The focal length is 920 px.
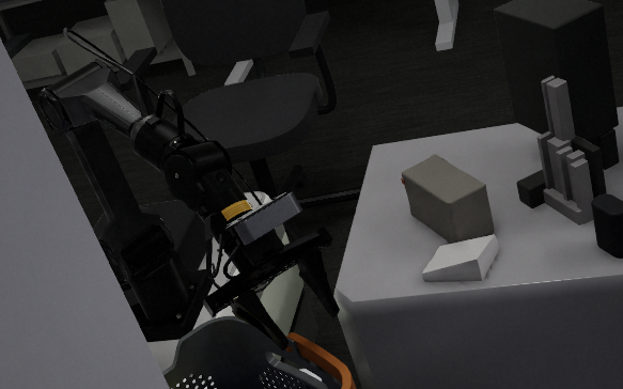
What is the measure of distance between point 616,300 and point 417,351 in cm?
39.0

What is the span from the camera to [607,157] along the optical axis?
6.283 feet

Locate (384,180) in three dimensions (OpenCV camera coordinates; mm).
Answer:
(169, -34, 2150)

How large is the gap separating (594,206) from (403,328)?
426 mm

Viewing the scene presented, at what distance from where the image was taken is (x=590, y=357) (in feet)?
5.709

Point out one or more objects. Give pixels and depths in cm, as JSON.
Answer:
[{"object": "white wedge-shaped block", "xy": [445, 268], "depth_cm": 174.3}, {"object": "beige-grey box", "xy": [465, 212], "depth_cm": 180.1}, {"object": "black rounded block", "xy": [608, 206], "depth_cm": 164.7}]

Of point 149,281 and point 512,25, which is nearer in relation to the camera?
point 149,281

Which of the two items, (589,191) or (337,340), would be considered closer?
(589,191)

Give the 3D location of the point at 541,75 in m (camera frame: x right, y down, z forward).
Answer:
(0.458, -0.238, 1.846)

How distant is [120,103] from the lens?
3.797 feet

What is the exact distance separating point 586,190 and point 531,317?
266 mm

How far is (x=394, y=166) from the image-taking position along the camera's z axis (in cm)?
219.0

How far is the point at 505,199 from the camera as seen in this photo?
1.941m

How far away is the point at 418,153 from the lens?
2211 millimetres

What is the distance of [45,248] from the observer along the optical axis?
603 millimetres

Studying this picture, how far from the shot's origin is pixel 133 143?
3.657 feet

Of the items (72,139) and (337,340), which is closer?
(72,139)

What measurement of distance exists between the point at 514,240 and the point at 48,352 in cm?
134.6
